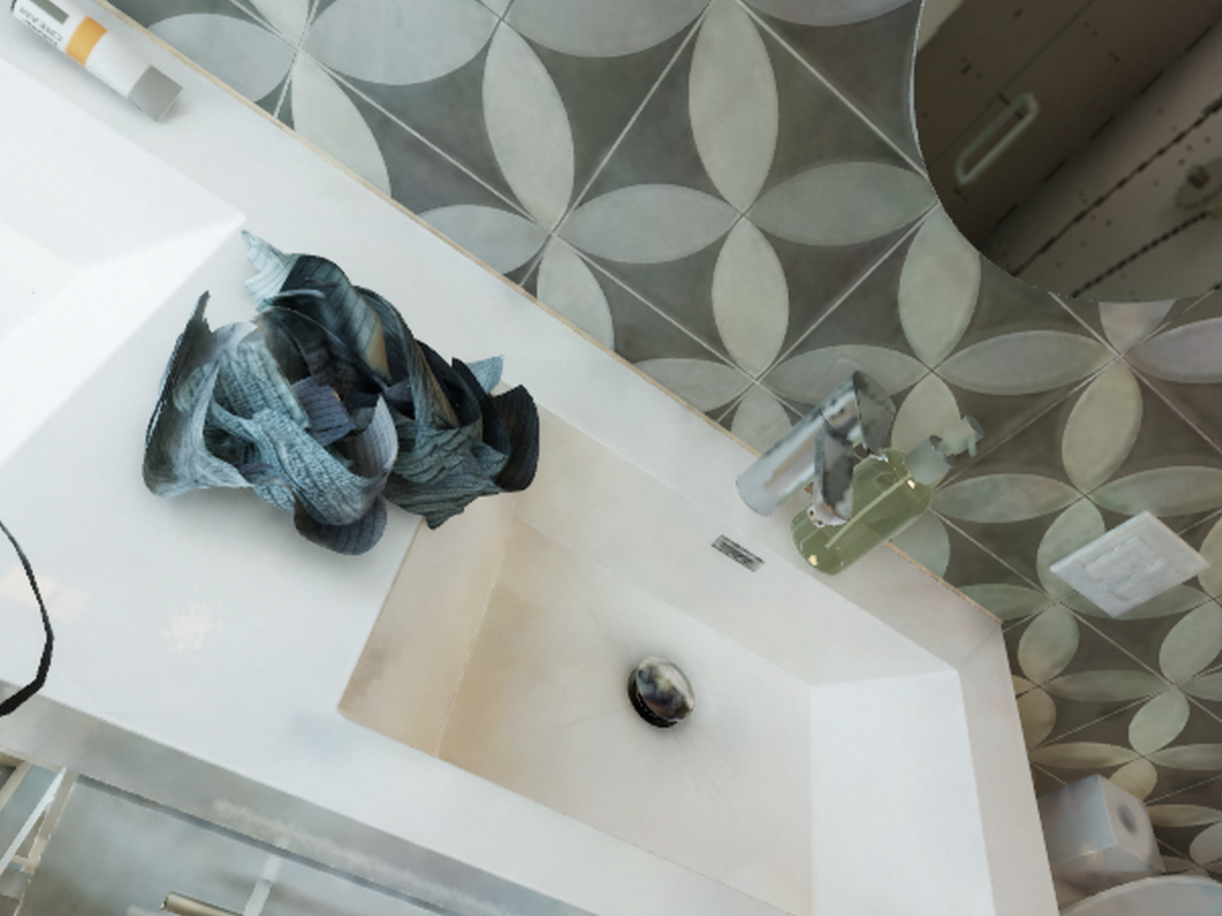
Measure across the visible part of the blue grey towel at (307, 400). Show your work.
Physical size ≈ 22.5 cm
Endpoints: (172, 352), (532, 481)
Apparent size = sqrt((532 - 172)^2 + (481 - 352)^2) = 382 px
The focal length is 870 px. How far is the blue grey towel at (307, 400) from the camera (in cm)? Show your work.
Distance = focal length * physical size / apparent size = 870 * 22.5 / 382 = 51.2 cm
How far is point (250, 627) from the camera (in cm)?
46.3
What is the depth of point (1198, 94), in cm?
59.0
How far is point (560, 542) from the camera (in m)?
0.816
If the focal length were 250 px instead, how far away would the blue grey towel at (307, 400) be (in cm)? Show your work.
Distance = focal length * physical size / apparent size = 250 * 22.5 / 382 = 14.7 cm
